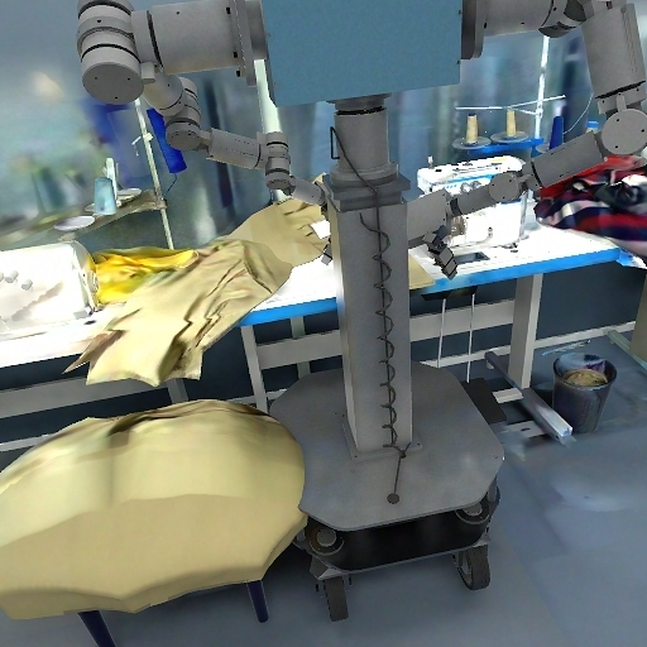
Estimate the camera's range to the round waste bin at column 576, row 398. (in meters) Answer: about 1.78 metres
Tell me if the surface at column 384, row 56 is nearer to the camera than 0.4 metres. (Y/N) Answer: N
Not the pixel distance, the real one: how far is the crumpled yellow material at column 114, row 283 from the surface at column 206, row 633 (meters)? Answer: about 0.99 metres
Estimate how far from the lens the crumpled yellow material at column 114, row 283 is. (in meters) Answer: about 1.51 metres
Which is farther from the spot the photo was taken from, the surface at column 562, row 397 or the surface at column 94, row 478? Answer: the surface at column 562, row 397
